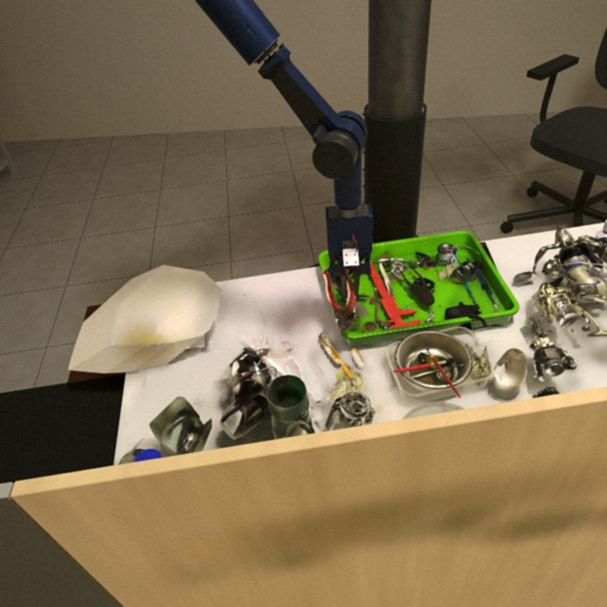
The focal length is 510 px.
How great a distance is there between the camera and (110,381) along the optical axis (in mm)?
1106

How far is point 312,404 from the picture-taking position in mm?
947

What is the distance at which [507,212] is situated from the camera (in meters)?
2.592

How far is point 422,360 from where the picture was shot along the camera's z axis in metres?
0.983

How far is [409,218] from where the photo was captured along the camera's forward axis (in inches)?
57.44

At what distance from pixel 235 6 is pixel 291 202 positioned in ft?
7.135

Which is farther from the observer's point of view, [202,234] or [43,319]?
[202,234]

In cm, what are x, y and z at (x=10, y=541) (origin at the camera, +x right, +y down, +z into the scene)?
(-34.4, 27.9, 59.7)

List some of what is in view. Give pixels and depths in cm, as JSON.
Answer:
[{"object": "cream-white faceted shell", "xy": [134, 340], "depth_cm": 101.5}]

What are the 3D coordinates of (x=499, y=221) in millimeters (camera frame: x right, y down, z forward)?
(981, -409, 2540)

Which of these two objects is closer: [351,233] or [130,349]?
[351,233]

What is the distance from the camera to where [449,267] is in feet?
3.814

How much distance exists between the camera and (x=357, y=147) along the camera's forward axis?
75.5 centimetres

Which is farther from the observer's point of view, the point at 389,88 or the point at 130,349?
the point at 389,88

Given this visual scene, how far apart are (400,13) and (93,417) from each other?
1.070m

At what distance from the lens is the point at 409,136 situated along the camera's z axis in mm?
1278

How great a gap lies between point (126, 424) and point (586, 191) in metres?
2.214

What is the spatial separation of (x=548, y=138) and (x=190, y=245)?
171.9 cm
